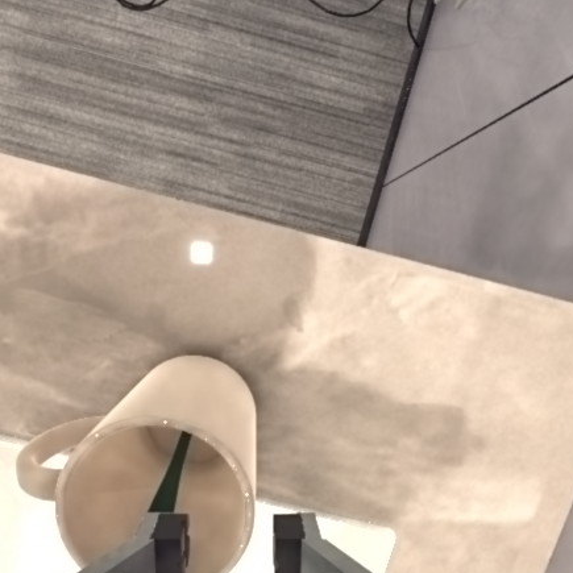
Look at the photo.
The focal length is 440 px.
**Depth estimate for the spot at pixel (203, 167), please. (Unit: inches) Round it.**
41 inches

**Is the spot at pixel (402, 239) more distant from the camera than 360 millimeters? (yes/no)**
Yes

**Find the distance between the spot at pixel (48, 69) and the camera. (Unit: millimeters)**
1009 millimeters

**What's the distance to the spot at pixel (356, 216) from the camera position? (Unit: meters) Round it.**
1.07 meters

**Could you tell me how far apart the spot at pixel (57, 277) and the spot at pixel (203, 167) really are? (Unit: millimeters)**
826 millimeters

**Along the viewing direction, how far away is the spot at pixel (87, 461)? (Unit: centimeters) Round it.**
17 centimeters

